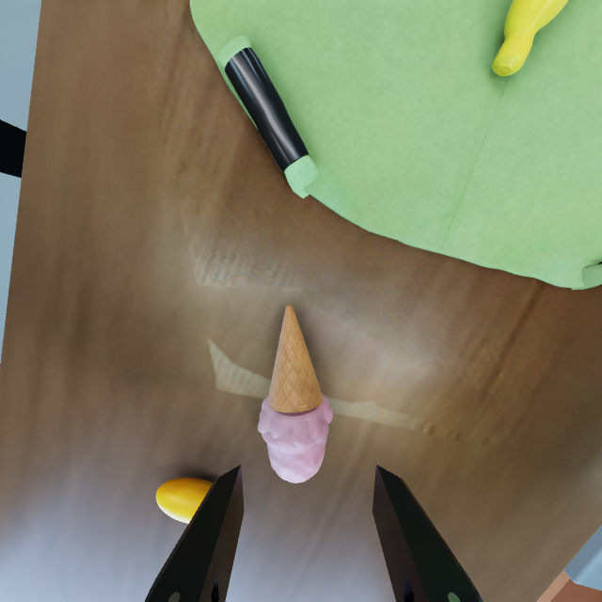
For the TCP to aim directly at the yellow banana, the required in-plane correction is 92 mm right and 193 mm up.
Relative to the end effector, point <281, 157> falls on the left.
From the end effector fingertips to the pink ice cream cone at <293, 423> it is 26 mm.
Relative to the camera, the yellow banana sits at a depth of 98 mm.
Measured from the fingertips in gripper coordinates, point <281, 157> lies 13 mm left, 144 mm up and 46 mm forward.
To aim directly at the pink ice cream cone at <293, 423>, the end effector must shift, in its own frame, up.
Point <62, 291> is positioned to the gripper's left.
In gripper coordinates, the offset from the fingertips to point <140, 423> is 113 mm left, 16 mm down and 56 mm forward.
